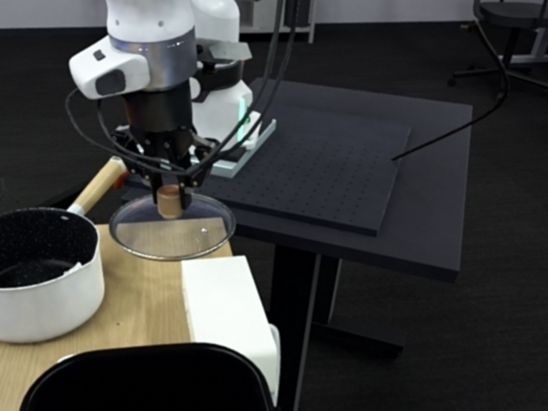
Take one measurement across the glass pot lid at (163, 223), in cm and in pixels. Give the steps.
Physical size ≈ 17.1 cm
Edges: (108, 223), (235, 223)
Size in the image = 235 - 108 = 127 px
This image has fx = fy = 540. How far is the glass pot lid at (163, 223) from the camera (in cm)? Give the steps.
Depth = focal length * physical size / size in the image = 540 * 17.1 / 127 = 72.7 cm
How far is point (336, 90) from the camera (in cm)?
132.4
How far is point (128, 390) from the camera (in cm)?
31.3
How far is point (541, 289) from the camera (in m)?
1.889
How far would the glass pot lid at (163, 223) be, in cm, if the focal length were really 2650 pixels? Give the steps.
Depth = focal length * physical size / size in the image = 2650 * 17.1 / 127 = 356.8 cm
